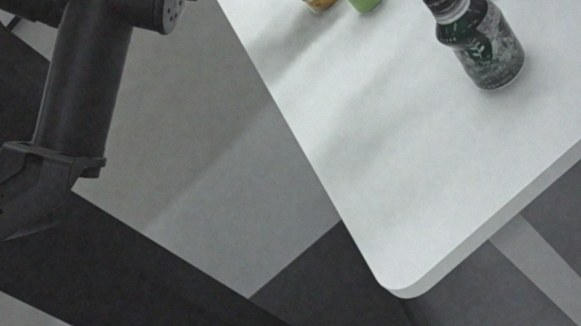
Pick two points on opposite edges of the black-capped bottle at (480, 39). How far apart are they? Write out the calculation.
Real size ≈ 6.3 cm
Edge pixels: (457, 59), (505, 19)
Apparent size = √((505 − 457)² + (59 − 19)²) = 62 px
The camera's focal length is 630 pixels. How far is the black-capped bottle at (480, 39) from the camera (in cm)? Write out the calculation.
Distance = focal length × real size ÷ apparent size = 630 × 6.3 ÷ 62 = 64.0 cm
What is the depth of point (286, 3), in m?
1.227
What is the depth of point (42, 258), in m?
1.127
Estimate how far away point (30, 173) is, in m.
0.632
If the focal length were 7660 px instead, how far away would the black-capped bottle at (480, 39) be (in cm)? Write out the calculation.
Distance = focal length × real size ÷ apparent size = 7660 × 6.3 ÷ 62 = 778.4 cm
